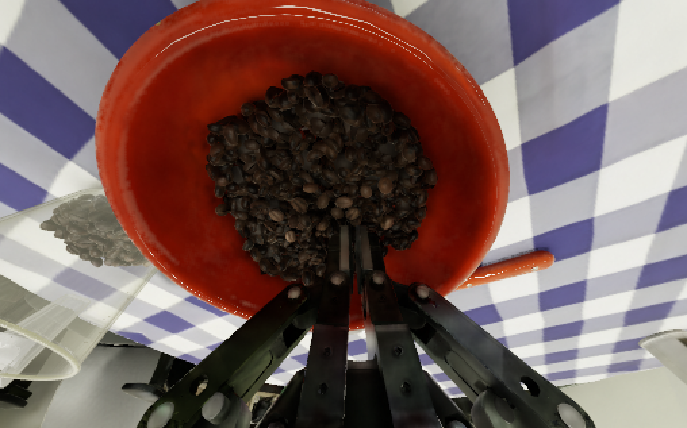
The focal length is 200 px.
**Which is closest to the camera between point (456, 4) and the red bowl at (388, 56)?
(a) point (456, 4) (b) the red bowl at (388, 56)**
(b) the red bowl at (388, 56)

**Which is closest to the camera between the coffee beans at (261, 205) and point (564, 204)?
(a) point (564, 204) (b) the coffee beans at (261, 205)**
(b) the coffee beans at (261, 205)

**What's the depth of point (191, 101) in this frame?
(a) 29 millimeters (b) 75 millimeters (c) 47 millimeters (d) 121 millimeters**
(b) 75 millimeters

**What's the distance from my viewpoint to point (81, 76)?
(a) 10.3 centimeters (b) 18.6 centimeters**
(a) 10.3 centimeters

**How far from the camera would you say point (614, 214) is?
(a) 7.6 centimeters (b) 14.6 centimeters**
(b) 14.6 centimeters

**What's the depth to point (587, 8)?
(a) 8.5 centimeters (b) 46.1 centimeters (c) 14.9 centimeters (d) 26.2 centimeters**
(a) 8.5 centimeters

